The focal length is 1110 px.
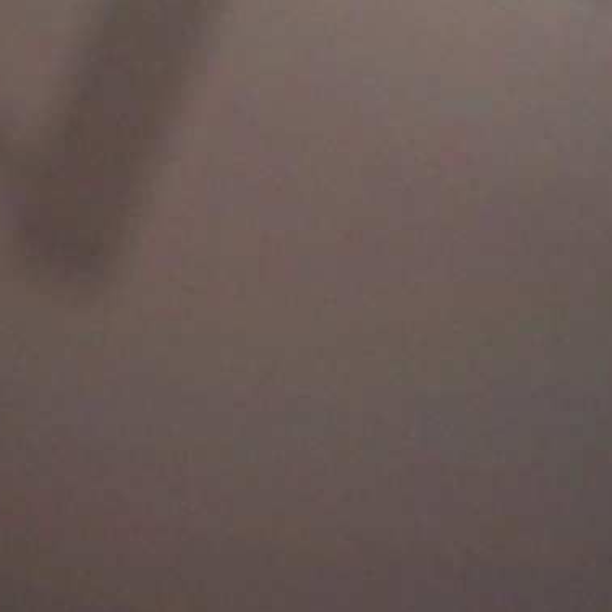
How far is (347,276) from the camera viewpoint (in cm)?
70.8

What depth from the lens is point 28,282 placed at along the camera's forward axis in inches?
25.29

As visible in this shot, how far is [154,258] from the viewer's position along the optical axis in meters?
0.664

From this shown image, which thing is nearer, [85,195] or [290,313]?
[85,195]

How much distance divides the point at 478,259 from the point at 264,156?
0.537 feet

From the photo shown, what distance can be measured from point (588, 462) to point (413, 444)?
0.454 ft

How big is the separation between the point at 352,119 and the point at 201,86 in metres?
0.097

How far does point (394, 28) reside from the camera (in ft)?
2.223

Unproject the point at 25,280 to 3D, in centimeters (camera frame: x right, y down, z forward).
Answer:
(-16.4, -1.5, 64.2)

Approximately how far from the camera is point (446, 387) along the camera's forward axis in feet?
2.467

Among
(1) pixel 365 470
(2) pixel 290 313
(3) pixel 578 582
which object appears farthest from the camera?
(3) pixel 578 582

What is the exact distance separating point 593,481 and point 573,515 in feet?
0.092

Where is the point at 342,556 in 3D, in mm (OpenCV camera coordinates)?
(24, 169, 758)

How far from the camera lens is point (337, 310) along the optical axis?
2.335ft

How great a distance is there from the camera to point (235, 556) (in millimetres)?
732

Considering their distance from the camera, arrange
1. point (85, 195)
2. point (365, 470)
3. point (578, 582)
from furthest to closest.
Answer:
1. point (578, 582)
2. point (365, 470)
3. point (85, 195)

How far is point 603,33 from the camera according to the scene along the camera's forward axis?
0.725m

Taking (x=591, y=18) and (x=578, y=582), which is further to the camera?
(x=578, y=582)

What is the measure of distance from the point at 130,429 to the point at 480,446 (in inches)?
9.61

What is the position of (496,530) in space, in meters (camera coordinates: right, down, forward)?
(0.133, 0.157, 0.794)

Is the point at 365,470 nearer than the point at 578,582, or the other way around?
the point at 365,470

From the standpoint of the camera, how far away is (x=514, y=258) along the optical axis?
2.442 ft

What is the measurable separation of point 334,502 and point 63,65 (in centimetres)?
33.4
